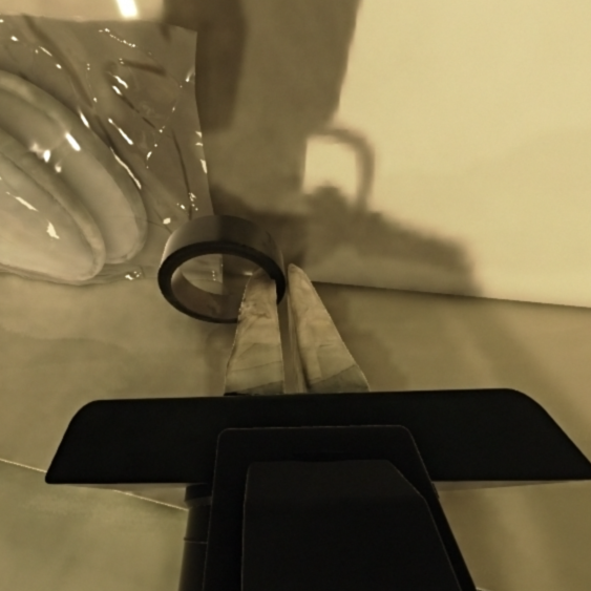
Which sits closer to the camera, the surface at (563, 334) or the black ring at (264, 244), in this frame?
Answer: Pretty sure it's the black ring at (264, 244).
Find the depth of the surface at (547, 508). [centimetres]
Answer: Roughly 10.9 centimetres from the viewpoint.
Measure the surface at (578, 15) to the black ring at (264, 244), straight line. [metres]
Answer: Approximately 0.112 metres.
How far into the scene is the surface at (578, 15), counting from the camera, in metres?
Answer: 0.094 metres from the camera.
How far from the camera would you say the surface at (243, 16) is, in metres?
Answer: Estimated at 0.089 metres.
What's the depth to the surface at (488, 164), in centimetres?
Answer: It's 12.3 centimetres away.
